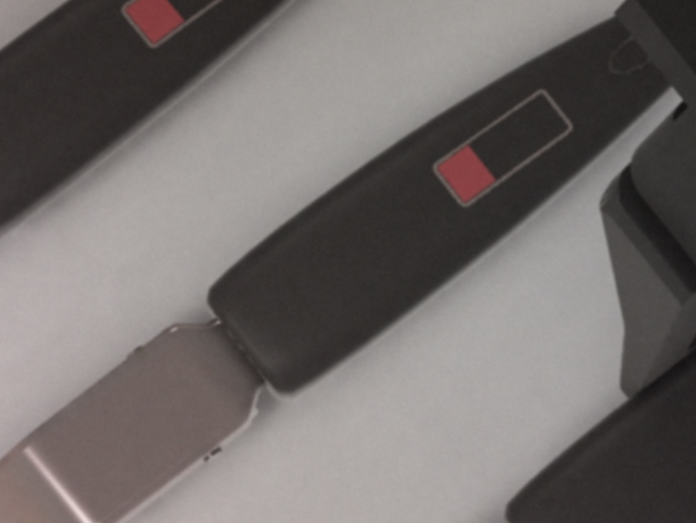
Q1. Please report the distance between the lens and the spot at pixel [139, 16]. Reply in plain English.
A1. I'd say 0.610 m.

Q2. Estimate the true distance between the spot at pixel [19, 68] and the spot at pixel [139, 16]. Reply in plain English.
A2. It comes to 0.022 m.

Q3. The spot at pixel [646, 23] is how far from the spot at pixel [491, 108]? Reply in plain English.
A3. I'd say 0.112 m.

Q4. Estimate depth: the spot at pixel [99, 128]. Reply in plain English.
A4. Close to 0.606 m.

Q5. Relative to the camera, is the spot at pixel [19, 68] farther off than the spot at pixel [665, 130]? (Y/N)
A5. Y

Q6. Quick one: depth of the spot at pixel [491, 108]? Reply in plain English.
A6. The depth is 0.611 m.

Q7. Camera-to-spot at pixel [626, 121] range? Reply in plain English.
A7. Depth: 0.617 m.

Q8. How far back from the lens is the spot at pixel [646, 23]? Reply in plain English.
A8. I'd estimate 0.501 m.

